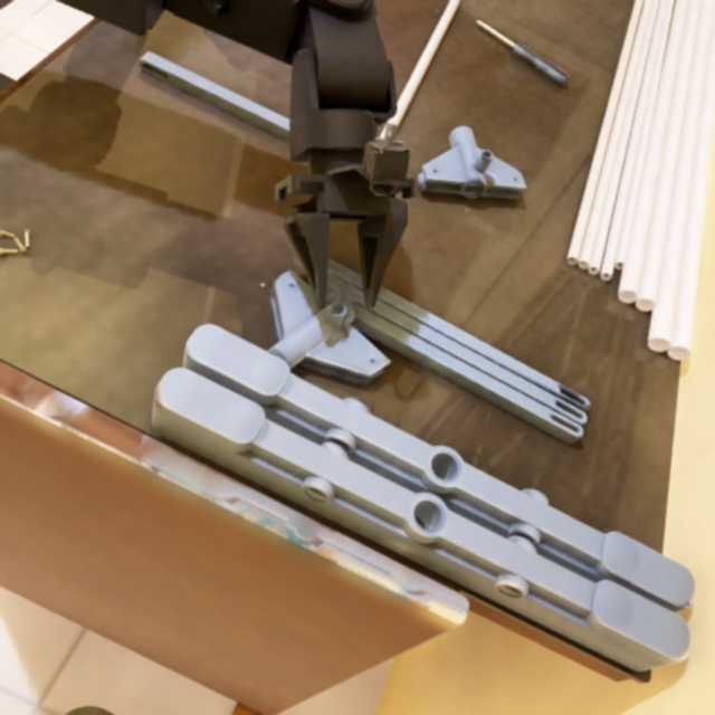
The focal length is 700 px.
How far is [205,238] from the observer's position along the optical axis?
637mm

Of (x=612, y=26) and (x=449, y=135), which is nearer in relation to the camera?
(x=449, y=135)

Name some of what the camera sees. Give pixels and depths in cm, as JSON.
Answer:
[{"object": "gray joint plate", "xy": [292, 306], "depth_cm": 60.2}, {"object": "thin white rod", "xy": [627, 121], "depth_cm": 91.8}, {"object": "thick white tube", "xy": [670, 283], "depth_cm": 75.7}, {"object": "gray base bar", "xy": [520, 573], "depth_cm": 50.5}]

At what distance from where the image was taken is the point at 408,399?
2.001 feet

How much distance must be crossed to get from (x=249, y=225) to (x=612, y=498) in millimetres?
413

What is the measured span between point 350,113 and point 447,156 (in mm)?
248

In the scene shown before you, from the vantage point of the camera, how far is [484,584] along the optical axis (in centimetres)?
52.1

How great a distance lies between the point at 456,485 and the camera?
0.53 m

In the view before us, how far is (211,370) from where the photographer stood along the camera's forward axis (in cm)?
51.8

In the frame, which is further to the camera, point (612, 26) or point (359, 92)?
point (612, 26)

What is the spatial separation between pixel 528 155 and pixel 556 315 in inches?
9.23

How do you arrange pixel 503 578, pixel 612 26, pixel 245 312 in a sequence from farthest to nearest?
pixel 612 26 > pixel 245 312 > pixel 503 578

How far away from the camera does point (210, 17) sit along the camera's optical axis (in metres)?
0.57

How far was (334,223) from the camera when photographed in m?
0.69

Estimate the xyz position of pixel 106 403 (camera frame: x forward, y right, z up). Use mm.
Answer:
(530, -190, -35)

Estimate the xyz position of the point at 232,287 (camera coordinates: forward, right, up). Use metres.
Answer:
(0.618, -0.110, 0.062)

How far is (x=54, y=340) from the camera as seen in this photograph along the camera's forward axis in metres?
0.54

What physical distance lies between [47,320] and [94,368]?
56 mm
